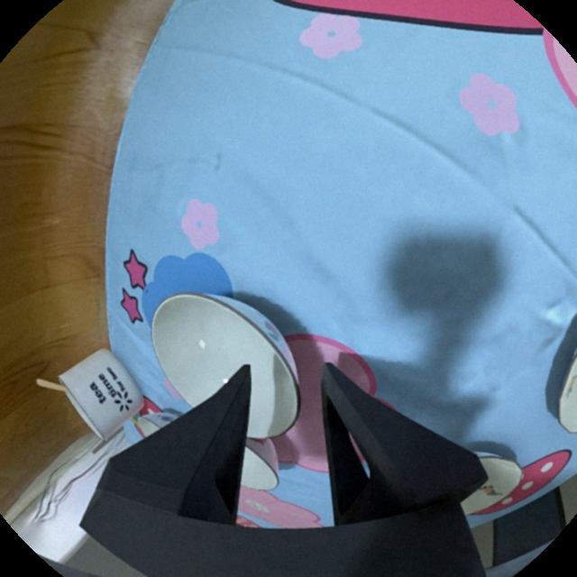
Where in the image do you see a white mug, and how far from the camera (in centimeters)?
(103, 408), 20.0 centimeters

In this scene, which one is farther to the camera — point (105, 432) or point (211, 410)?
point (105, 432)

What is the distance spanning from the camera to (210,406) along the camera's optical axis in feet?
0.210

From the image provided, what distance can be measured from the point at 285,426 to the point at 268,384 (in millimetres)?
32

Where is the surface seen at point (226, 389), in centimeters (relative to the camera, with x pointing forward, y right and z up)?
(7.7, -2.0, -3.3)

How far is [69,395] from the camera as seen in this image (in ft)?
0.734

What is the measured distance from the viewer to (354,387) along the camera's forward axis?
7.6cm

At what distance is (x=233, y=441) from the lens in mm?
83

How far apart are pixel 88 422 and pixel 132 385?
108 mm

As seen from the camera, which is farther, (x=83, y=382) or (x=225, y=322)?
(x=83, y=382)

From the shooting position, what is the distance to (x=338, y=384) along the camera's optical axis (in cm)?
7.9

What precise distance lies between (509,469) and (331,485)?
145mm

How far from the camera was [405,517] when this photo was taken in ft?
0.087

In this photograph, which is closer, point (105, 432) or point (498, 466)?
point (498, 466)

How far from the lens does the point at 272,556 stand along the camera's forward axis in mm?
23

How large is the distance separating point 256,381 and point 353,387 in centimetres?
8.3

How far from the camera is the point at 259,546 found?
0.024 metres

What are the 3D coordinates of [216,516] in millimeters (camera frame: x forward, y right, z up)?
(44, -18, -58)
